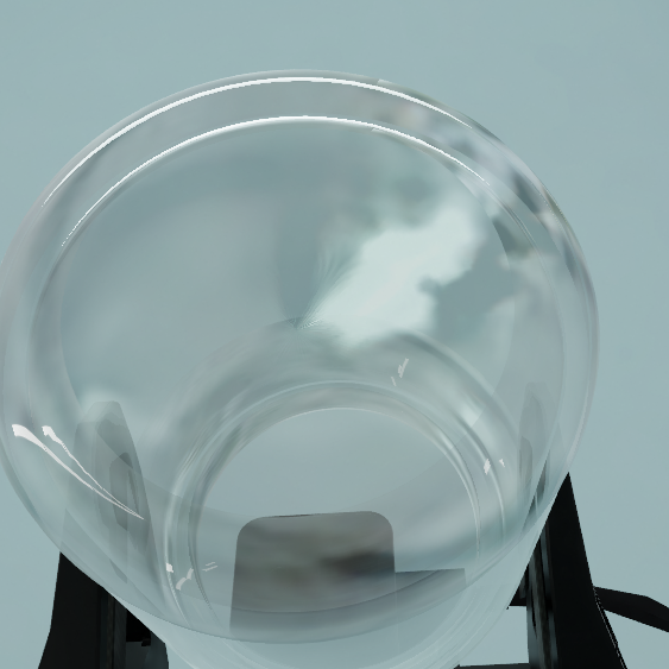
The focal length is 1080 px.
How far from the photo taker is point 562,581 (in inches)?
7.11

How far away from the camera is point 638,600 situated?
0.29m

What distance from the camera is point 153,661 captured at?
0.23m

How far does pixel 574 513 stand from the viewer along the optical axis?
0.595ft

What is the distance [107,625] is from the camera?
18.5cm

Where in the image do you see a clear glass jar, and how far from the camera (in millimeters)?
[296, 313], 137 millimeters

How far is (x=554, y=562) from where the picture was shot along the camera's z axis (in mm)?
181

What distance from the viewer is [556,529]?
18.1 cm

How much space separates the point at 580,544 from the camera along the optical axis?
0.593 feet
